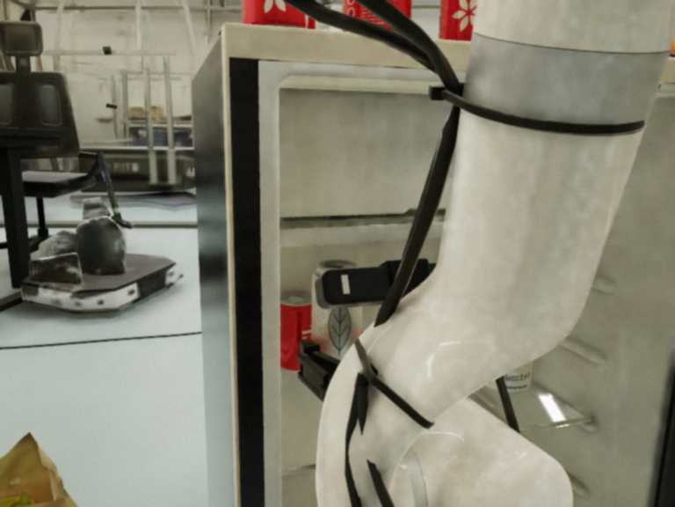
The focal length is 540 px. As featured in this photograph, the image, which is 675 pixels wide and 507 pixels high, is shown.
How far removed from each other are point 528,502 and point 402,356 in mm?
127

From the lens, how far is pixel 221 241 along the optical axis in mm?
448

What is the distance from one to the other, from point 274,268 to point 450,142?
0.540 ft

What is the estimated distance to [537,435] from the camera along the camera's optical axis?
744 mm

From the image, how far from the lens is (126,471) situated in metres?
1.217

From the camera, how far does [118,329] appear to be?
209.9 centimetres

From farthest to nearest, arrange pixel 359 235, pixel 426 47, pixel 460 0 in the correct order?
pixel 359 235
pixel 460 0
pixel 426 47

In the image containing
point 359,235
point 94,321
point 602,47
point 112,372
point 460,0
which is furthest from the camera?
point 94,321

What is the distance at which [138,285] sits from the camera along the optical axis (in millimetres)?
2380

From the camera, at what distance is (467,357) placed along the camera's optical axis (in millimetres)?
298

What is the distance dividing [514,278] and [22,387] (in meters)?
1.725

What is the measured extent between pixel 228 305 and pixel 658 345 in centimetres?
43.6

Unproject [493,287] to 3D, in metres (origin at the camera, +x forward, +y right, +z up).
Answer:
(0.287, 0.083, -0.018)

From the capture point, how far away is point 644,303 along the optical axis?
0.566 metres

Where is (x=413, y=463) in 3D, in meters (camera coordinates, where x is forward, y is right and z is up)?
(0.363, 0.051, -0.141)

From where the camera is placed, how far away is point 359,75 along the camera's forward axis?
0.386 meters

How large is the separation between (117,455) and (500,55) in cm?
131.9

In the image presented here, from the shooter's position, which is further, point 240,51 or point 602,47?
point 240,51

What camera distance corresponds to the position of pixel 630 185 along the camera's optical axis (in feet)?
1.888

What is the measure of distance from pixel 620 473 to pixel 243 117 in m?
0.565

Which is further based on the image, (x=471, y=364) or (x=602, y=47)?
(x=471, y=364)

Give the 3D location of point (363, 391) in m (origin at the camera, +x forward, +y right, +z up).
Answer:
(0.310, 0.015, -0.079)

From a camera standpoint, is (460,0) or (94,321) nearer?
(460,0)
